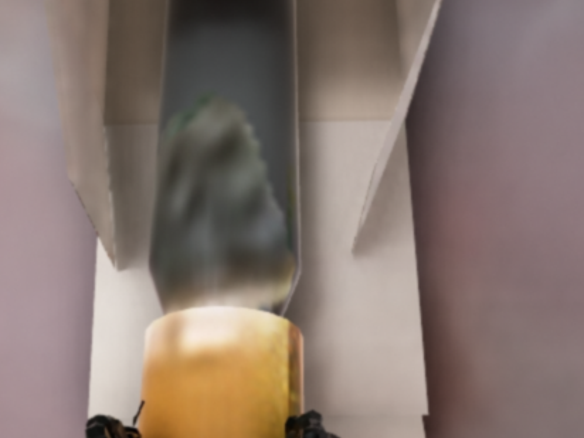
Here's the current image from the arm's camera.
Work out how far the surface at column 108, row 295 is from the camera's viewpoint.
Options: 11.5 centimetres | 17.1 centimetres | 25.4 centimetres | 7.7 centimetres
11.5 centimetres

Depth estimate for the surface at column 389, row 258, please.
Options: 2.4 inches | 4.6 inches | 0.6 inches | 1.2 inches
4.6 inches

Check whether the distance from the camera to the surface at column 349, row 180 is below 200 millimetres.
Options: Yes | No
Yes

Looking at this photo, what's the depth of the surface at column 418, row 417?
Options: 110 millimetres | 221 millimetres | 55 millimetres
110 millimetres

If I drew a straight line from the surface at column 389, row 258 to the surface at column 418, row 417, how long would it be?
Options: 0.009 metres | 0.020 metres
0.020 metres

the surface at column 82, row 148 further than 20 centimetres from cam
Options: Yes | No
No

